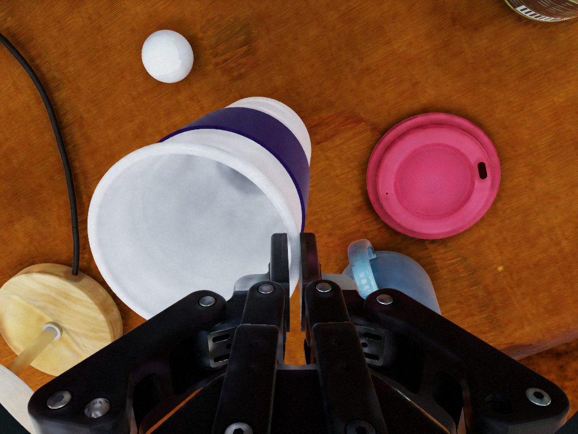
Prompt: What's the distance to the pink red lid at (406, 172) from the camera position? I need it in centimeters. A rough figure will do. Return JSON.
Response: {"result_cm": 34}

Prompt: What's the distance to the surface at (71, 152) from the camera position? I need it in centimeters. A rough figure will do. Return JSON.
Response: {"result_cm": 41}

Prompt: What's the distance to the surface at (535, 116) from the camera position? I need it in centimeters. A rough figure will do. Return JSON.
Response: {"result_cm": 34}

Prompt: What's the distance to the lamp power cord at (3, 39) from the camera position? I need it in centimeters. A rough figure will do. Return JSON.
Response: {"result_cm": 38}

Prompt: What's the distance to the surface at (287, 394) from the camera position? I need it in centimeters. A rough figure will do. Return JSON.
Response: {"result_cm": 11}

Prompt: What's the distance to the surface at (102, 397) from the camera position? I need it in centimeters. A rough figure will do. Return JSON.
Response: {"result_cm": 11}

